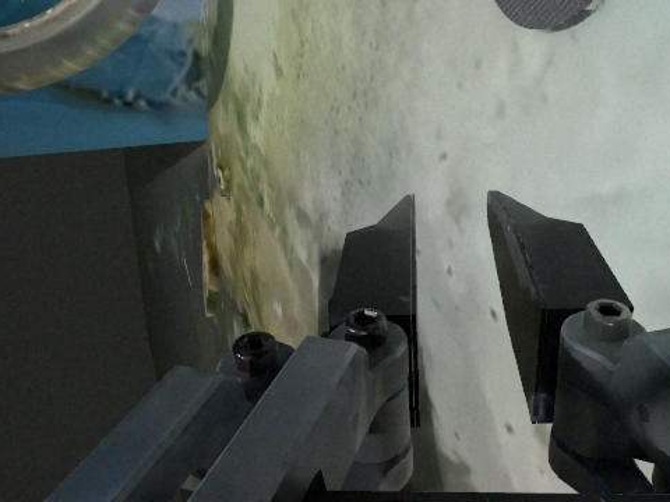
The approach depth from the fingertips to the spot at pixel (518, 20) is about twenty-one centimetres.
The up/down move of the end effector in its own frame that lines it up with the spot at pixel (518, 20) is two centimetres up.
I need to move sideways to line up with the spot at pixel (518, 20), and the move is five centimetres to the right.
